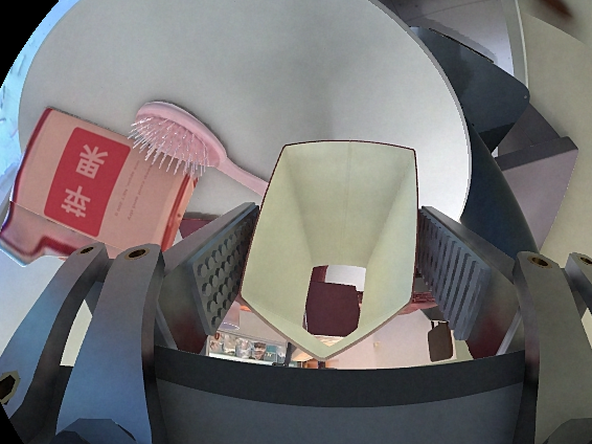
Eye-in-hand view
alignment offset from the tool axis to the pink hairbrush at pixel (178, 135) (mm):
130 to the left; 53 up
the pink hairbrush forward distance from tips along the gripper's axis (mm):
84
